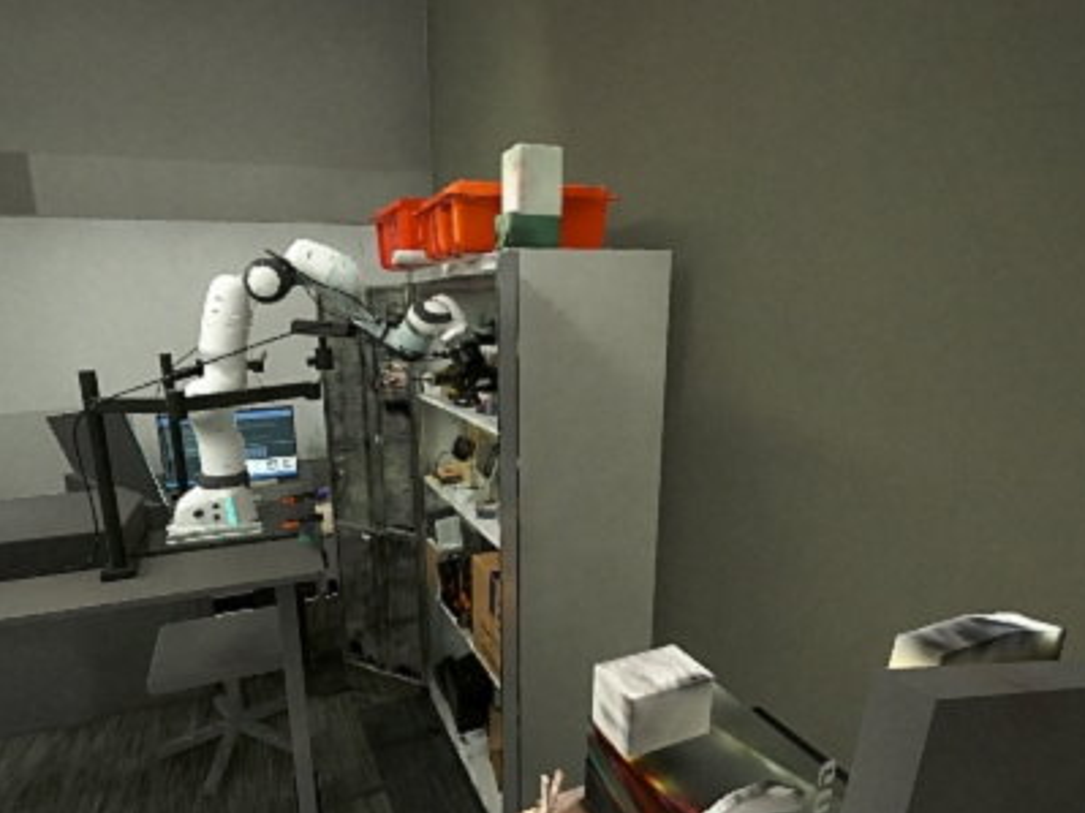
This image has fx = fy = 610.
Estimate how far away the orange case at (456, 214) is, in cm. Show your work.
Real size ≈ 19.0 cm
Endpoints: (456, 182), (456, 261)
Apparent size = 261 - 182 = 79 px
Depth = focal length * real size / apparent size = 610 * 19.0 / 79 = 146.7 cm
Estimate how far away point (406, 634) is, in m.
2.499
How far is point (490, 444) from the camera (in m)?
2.105
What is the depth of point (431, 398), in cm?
213.9
